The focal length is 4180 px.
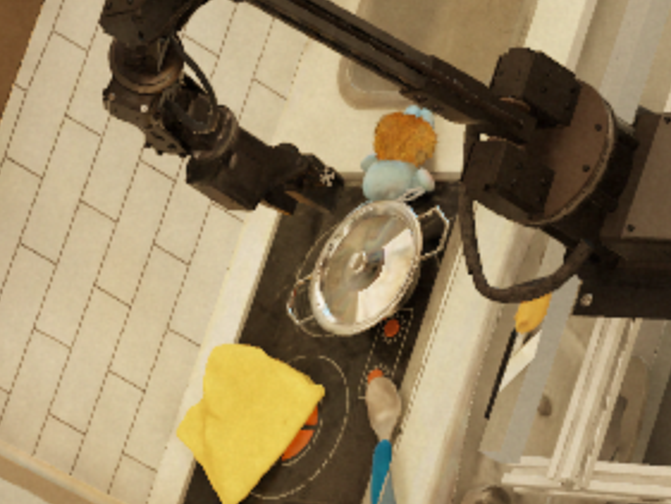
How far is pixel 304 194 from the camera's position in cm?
281.8

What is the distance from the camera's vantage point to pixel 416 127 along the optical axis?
2927 mm

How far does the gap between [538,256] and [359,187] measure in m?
0.163

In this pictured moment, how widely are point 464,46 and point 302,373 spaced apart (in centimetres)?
30.2

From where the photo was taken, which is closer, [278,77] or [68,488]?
[68,488]

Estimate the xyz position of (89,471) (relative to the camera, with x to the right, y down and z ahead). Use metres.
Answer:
(-0.175, 0.156, 2.963)

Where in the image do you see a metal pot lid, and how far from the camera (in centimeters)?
[371, 268], 288.1 centimeters

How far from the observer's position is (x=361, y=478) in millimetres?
2845

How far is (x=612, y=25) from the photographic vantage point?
292.8 centimetres

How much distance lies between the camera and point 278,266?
3.003 meters

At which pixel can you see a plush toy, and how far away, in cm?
[399,163], 292.5 cm

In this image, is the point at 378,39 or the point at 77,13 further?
the point at 77,13

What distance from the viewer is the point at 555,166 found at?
2.611 m

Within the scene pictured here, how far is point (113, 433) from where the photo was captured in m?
2.977

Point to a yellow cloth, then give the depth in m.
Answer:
(244,440), 2.923 m

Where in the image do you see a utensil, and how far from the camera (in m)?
(383, 397), 2.856 m

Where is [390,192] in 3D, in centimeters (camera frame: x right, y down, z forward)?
(3.8, -4.2, 292.0)

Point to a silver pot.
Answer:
[316,294]

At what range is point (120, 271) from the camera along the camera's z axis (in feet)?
9.775

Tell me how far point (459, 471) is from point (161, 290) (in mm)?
297

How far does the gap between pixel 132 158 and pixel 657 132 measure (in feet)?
1.673
